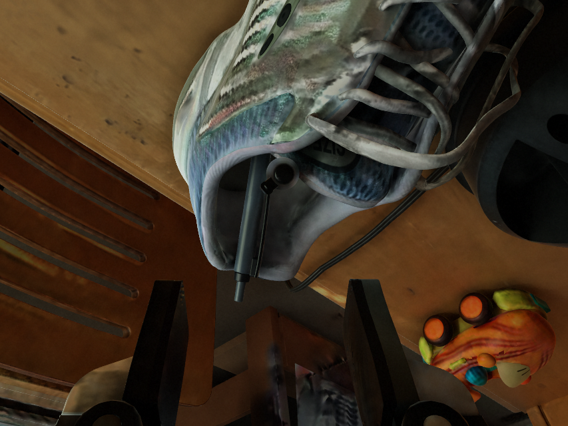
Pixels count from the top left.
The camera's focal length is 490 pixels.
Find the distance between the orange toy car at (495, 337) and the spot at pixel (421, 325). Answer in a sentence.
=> The direct distance between the orange toy car at (495, 337) and the spot at pixel (421, 325) works out to 3.0 inches.
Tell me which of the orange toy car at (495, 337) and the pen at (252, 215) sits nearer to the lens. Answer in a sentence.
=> For the orange toy car at (495, 337) versus the pen at (252, 215), closer to the camera is the pen.
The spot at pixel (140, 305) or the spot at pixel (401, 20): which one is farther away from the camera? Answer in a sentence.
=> Of the spot at pixel (140, 305) and the spot at pixel (401, 20), the more remote from the camera is the spot at pixel (140, 305).
